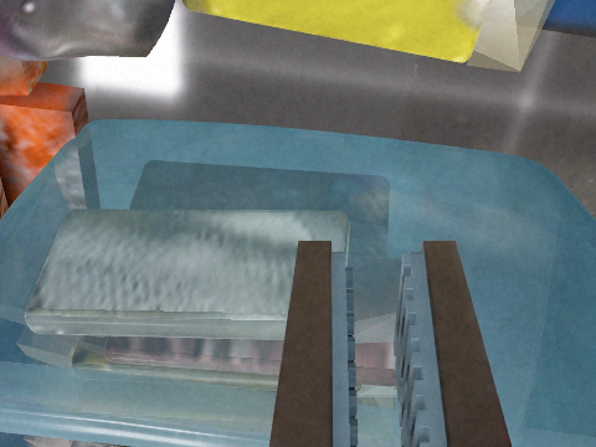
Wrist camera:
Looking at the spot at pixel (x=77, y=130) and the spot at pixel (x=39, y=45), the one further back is the spot at pixel (x=77, y=130).
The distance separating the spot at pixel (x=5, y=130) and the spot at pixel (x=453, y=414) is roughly 0.161 m.
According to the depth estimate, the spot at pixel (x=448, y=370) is 0.096 m from the camera.
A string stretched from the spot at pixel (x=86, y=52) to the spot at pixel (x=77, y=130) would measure 0.035 m.
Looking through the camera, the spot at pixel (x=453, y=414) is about 0.092 m away.
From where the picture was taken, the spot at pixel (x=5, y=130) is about 0.212 m away.
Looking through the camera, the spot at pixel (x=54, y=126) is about 0.210 m away.
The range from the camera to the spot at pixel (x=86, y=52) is 0.183 m.
